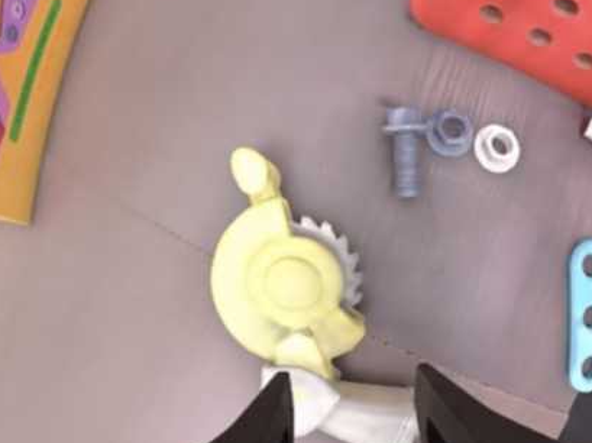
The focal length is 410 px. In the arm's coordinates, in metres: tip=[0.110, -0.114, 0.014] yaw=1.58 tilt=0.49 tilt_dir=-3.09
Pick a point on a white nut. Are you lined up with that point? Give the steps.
White nut: at (510, 159)
Where the gripper would land: (347, 332)
Error right in the picture ≈ 0.108 m
Error up in the picture ≈ 0.094 m
Picture right, in the arm's axes = (cos(yaw), sin(yaw)) = (cos(1.58), sin(1.58)) = (-0.009, 1.000)
Picture up, in the arm's axes = (-sin(yaw), cos(yaw)) = (-1.000, -0.009)
Move = error right * picture right + error up * picture up = 0.108 * (-0.009, 1.000) + 0.094 * (-1.000, -0.009) = (-0.095, 0.107) m
New position = tip + move = (0.110, -0.114) + (-0.095, 0.107) = (0.015, -0.007) m
Length of the move = sqrt((-0.095)^2 + 0.107^2) = 0.143 m
Lined up (within 0.02 m)? 0.143 >= 0.02, so no
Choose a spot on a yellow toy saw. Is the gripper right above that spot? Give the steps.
Yellow toy saw: at (294, 267)
Where the gripper would land: (347, 332)
Error right in the picture ≈ -0.025 m
Error up in the picture ≈ 0.034 m
Picture right, in the arm's axes = (cos(yaw), sin(yaw)) = (cos(1.58), sin(1.58)) = (-0.009, 1.000)
Picture up, in the arm's axes = (-sin(yaw), cos(yaw)) = (-1.000, -0.009)
Move = error right * picture right + error up * picture up = -0.025 * (-0.009, 1.000) + 0.034 * (-1.000, -0.009) = (-0.034, -0.025) m
New position = tip + move = (0.110, -0.114) + (-0.034, -0.025) = (0.076, -0.139) m
Length of the move = sqrt((-0.034)^2 + (-0.025)^2) = 0.042 m
Lined up (within 0.02 m)? 0.042 >= 0.02, so no
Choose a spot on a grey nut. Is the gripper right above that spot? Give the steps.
Grey nut: at (456, 146)
Where the gripper would land: (347, 332)
Error right in the picture ≈ 0.075 m
Error up in the picture ≈ 0.105 m
Picture right, in the arm's axes = (cos(yaw), sin(yaw)) = (cos(1.58), sin(1.58)) = (-0.009, 1.000)
Picture up, in the arm's axes = (-sin(yaw), cos(yaw)) = (-1.000, -0.009)
Move = error right * picture right + error up * picture up = 0.075 * (-0.009, 1.000) + 0.105 * (-1.000, -0.009) = (-0.106, 0.074) m
New position = tip + move = (0.110, -0.114) + (-0.106, 0.074) = (0.004, -0.040) m
Length of the move = sqrt((-0.106)^2 + 0.074^2) = 0.129 m
Lined up (within 0.02 m)? 0.129 >= 0.02, so no
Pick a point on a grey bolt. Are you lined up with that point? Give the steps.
Grey bolt: at (407, 120)
Where the gripper would land: (347, 332)
Error right in the picture ≈ 0.040 m
Error up in the picture ≈ 0.116 m
Picture right, in the arm's axes = (cos(yaw), sin(yaw)) = (cos(1.58), sin(1.58)) = (-0.009, 1.000)
Picture up, in the arm's axes = (-sin(yaw), cos(yaw)) = (-1.000, -0.009)
Move = error right * picture right + error up * picture up = 0.040 * (-0.009, 1.000) + 0.116 * (-1.000, -0.009) = (-0.116, 0.039) m
New position = tip + move = (0.110, -0.114) + (-0.116, 0.039) = (-0.006, -0.075) m
Length of the move = sqrt((-0.116)^2 + 0.039^2) = 0.122 m
Lined up (within 0.02 m)? 0.122 >= 0.02, so no
